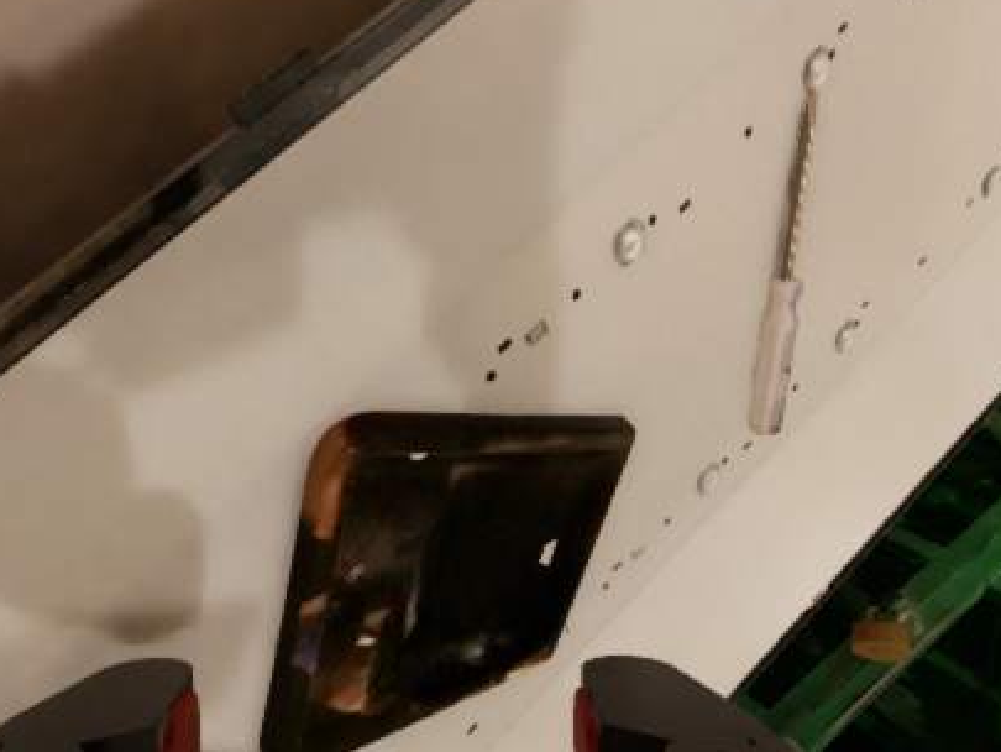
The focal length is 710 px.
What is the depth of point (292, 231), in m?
0.19
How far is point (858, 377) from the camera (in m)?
0.43
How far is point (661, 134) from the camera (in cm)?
27.6
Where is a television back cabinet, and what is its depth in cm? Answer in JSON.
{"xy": [253, 147], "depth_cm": 16.3}
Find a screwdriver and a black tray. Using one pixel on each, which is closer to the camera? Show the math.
Screwdriver: at (769, 389), depth ≈ 36.1 cm
Black tray: at (396, 651), depth ≈ 30.5 cm
Compare the depths: 30.5 < 36.1
Answer: black tray
